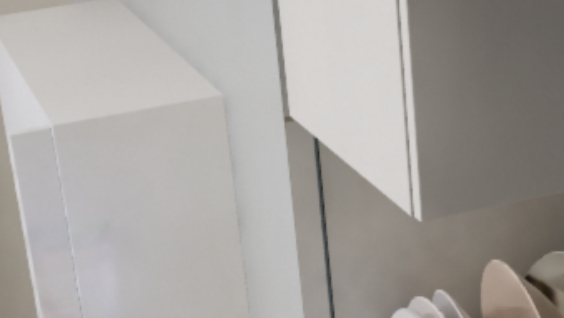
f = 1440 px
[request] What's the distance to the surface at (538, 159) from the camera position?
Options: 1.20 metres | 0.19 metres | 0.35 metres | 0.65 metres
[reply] 1.20 metres
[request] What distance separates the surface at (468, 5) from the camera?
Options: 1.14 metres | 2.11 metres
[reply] 1.14 metres
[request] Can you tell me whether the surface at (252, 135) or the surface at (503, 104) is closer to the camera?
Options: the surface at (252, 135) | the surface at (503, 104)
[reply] the surface at (503, 104)
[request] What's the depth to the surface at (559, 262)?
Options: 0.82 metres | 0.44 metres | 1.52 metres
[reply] 1.52 metres
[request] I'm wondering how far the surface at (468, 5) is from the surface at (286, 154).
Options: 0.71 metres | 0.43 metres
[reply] 0.43 metres
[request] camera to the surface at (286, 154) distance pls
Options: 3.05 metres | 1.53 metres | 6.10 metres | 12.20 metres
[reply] 1.53 metres
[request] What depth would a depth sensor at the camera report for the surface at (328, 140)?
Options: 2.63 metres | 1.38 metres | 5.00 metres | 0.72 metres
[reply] 1.38 metres
